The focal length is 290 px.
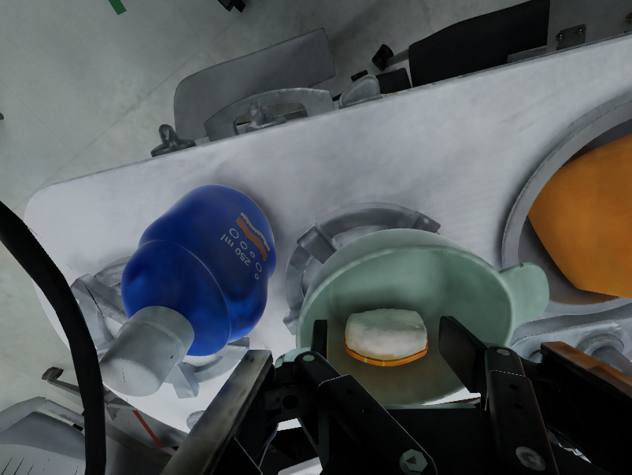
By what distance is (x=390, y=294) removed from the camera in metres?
0.197

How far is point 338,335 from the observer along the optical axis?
20.5 centimetres

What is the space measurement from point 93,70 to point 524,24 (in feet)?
3.773

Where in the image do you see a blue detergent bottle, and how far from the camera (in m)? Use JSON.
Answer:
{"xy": [211, 257], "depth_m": 0.137}

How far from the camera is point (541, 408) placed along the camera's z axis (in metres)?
0.101

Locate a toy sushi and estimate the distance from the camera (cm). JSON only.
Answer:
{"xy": [408, 342], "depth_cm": 17.7}

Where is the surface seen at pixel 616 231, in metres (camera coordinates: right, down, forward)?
(0.209, -0.004, 0.193)

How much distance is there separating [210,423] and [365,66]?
3.463ft

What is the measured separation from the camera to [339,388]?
8.5cm

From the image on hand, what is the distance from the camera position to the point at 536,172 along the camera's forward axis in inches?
7.30

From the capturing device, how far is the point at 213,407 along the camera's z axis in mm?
81

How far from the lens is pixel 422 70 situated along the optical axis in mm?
566

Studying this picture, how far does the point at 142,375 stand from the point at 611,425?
150mm

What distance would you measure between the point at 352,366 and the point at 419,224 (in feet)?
0.352

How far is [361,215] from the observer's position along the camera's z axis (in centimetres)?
19.7

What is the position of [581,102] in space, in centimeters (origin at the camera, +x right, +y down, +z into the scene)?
(16.1, -8.1, 17.7)

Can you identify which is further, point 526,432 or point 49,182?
point 49,182

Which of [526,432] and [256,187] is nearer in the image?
[526,432]

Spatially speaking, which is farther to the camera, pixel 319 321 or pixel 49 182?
pixel 49 182
